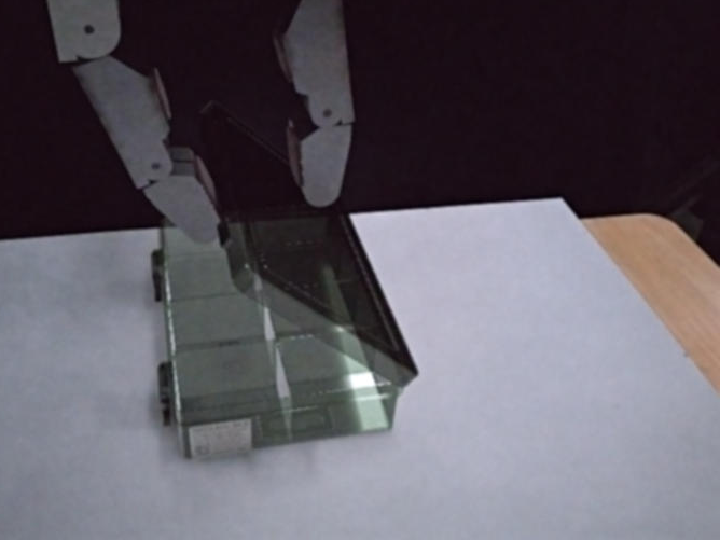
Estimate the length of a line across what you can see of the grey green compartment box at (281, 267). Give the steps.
Real size ≈ 15.3 cm
Endpoints: (154, 287), (367, 255)
Apparent size = √((367 − 154)² + (287 − 255)²) = 215 px
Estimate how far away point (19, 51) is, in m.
1.40
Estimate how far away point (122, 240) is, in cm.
61.5
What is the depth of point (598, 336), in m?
0.54
